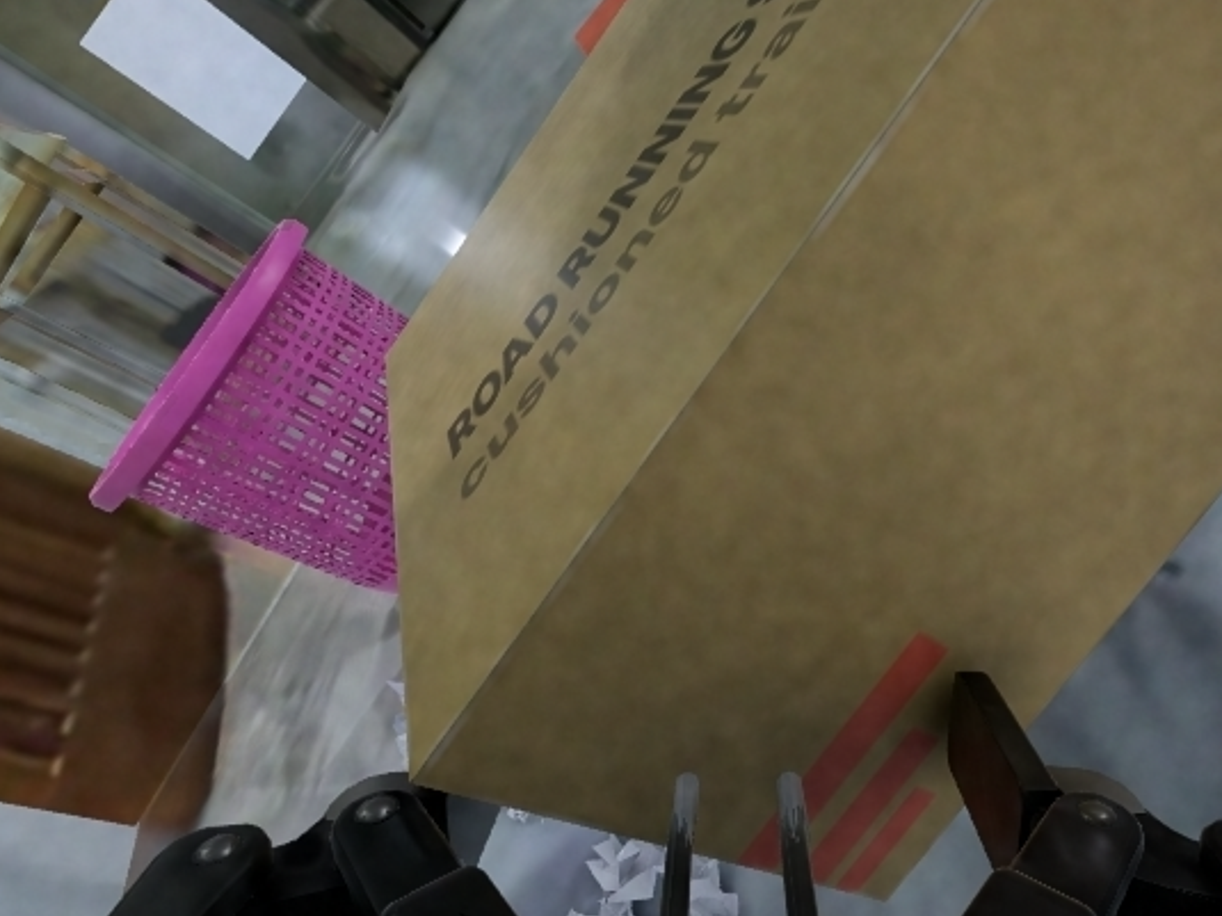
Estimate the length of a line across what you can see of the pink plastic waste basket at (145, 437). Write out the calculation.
True size ≈ 27.9 cm
Opposite edges: (244, 541), (326, 265)
Size in pixels = √((326 - 244)² + (541 - 265)²) = 288 px
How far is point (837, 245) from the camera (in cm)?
10.2
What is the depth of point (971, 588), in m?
0.140
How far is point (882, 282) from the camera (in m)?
0.107
